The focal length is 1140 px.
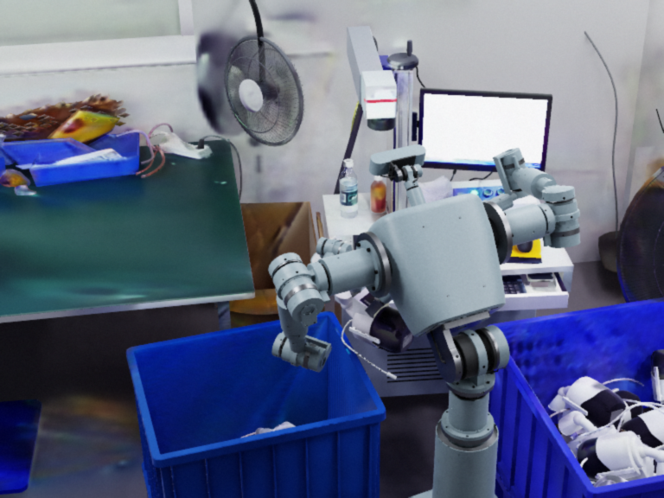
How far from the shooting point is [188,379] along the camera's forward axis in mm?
3729

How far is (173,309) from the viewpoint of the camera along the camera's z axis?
4.984 metres

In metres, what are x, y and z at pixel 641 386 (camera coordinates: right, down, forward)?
(1.056, 0.468, 3.900)

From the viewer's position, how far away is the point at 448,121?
3865 millimetres

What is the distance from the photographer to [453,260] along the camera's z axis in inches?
109.65

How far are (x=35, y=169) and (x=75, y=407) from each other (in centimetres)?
92.7

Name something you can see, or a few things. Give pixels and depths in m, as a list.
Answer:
- blue tray (75, 173): 4.358 m
- white power strip (190, 152): 4.535 m
- fan (265, 113): 4.281 m

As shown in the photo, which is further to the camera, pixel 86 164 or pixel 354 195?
pixel 86 164

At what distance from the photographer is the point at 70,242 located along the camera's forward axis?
3.974m

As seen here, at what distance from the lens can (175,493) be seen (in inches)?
128.27

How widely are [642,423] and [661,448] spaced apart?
165mm

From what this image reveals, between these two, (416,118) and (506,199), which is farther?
(416,118)

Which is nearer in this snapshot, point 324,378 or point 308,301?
point 308,301

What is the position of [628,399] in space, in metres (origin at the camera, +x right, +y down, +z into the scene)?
(0.987, 0.499, 3.793)

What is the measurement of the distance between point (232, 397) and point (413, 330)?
45.53 inches

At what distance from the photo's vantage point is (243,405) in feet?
12.608

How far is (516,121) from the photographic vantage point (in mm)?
3831

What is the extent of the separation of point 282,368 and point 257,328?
19.2 cm
